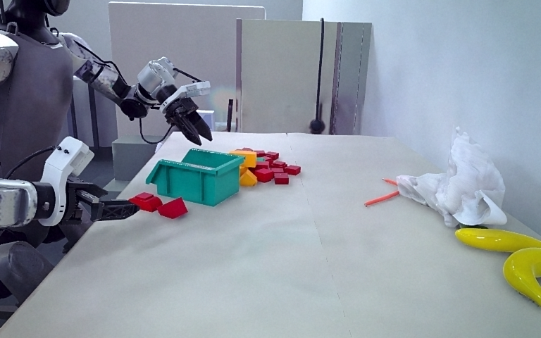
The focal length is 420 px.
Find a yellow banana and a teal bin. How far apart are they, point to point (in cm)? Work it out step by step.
Yellow banana: pixel (490, 241), depth ≈ 67.7 cm
Teal bin: pixel (203, 175), depth ≈ 82.1 cm
Gap across the image ≈ 49.8 cm
Depth gap = 82.1 - 67.7 = 14.4 cm
Distance = √(gap across the image² + depth gap²) = √(49.8² + 14.4²) = 51.8 cm
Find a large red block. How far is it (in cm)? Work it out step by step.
Pixel: (170, 210)
Edges: (160, 215), (184, 204)
Size in pixels = √((184 - 160)² + (215 - 204)²) = 26 px
Actual size ≈ 4.9 cm
Depth = focal length · actual size / size in pixels = 420 · 4.9 / 26 = 79.2 cm
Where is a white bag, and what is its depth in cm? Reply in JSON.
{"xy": [479, 192], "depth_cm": 69.6}
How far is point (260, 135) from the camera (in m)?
1.457
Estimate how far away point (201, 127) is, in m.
0.928
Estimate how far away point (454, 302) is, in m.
0.549
